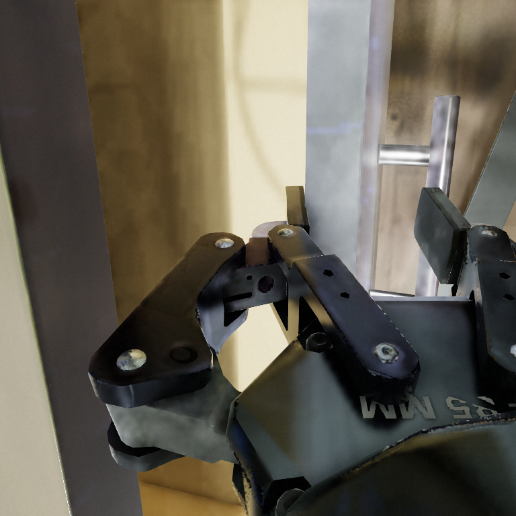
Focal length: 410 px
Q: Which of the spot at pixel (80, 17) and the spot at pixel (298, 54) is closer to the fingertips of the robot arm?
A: spot at pixel (298, 54)
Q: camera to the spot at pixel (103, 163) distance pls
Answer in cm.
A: 30.4
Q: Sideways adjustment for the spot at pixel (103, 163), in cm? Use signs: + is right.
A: -16.3
